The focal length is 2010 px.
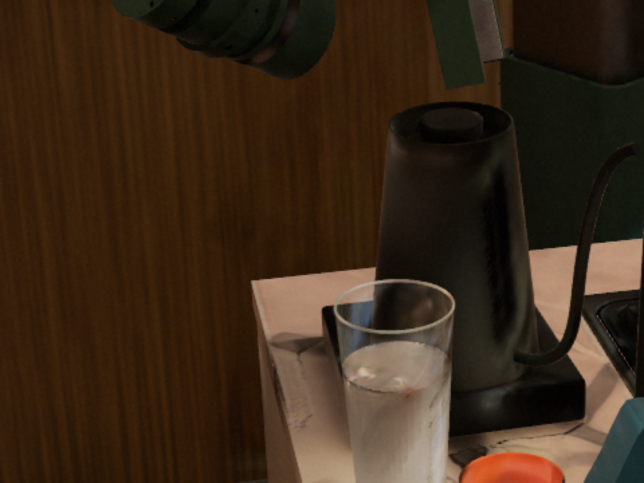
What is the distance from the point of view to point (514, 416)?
48.22 inches

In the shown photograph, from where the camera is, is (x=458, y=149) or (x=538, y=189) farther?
(x=538, y=189)

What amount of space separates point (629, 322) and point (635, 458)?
1.581 feet

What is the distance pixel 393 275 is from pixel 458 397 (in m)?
0.083

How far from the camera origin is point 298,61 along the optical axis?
1263mm

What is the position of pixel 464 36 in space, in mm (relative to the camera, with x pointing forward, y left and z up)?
(1150, -82, 117)

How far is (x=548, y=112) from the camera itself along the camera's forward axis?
1.722 m

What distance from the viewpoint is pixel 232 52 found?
1234mm

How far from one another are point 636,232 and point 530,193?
0.104 meters

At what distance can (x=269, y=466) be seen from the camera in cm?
148.3

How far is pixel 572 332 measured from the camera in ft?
3.894

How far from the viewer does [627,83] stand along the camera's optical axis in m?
1.668

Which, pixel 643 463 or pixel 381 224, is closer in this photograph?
pixel 643 463

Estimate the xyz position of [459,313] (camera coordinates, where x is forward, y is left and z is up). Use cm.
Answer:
(120.0, -8.2, -4.3)

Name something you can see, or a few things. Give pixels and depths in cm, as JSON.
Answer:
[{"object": "black electric gooseneck kettle", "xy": [474, 232], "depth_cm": 118.7}]

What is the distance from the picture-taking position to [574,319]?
46.58 inches

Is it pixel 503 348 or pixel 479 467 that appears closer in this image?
pixel 479 467

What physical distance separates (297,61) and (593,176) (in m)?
0.506
